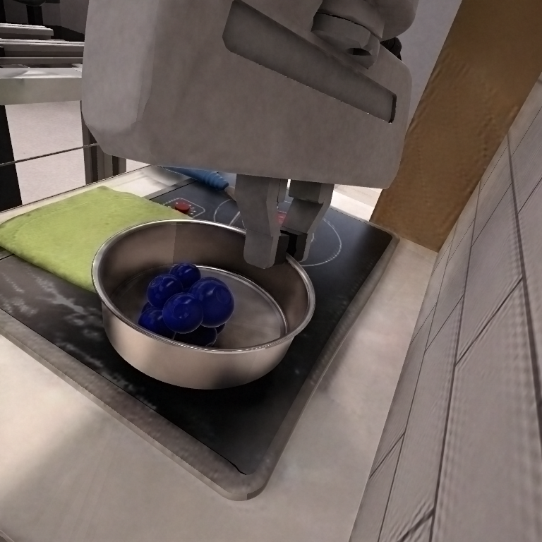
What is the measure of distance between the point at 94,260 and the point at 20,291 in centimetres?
7.3

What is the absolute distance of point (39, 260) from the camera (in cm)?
21.7

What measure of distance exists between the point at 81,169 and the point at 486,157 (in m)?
1.503

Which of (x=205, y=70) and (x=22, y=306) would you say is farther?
(x=22, y=306)

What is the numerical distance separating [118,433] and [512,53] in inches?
13.53

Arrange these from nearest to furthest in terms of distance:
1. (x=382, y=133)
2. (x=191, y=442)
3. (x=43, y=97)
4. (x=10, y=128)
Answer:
(x=191, y=442) → (x=382, y=133) → (x=43, y=97) → (x=10, y=128)

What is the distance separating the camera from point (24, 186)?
1278mm

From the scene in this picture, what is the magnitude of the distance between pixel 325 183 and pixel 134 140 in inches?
4.63

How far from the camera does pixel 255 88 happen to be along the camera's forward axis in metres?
0.138

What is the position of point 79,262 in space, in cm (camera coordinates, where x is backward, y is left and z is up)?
(-22.3, 11.2, 0.5)

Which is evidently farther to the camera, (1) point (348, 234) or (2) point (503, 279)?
(1) point (348, 234)

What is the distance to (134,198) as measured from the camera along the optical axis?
295 millimetres

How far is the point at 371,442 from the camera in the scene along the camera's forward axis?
18.0cm

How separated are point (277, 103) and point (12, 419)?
0.164 metres

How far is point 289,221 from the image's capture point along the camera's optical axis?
0.718 ft

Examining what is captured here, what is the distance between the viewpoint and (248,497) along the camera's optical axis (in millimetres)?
147

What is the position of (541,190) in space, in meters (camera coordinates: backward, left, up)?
(-0.124, -0.088, 0.026)

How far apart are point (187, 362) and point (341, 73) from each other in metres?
0.149

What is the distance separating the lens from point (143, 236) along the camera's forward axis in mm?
196

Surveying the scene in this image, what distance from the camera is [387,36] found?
0.191 metres

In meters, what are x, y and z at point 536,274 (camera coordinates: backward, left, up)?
(-0.093, -0.065, -0.001)

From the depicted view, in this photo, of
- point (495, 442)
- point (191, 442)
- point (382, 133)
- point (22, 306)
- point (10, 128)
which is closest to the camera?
point (495, 442)

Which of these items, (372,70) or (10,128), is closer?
(372,70)
